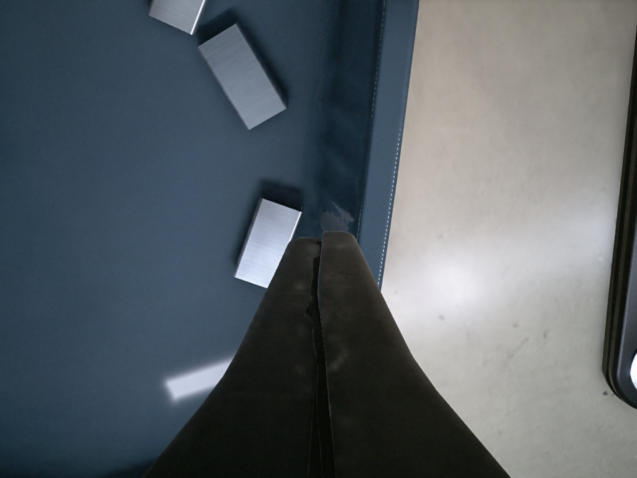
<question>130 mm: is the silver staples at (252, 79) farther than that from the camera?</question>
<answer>Yep</answer>
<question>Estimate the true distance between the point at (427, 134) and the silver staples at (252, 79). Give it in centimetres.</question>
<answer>Approx. 5.3 cm</answer>
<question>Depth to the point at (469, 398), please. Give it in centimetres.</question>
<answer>Approx. 25.5 cm</answer>
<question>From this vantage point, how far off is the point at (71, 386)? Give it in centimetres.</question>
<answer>Approx. 24.9 cm</answer>
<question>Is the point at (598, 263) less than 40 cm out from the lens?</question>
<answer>Yep</answer>
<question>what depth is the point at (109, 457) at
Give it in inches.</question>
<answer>Approx. 10.3 in</answer>
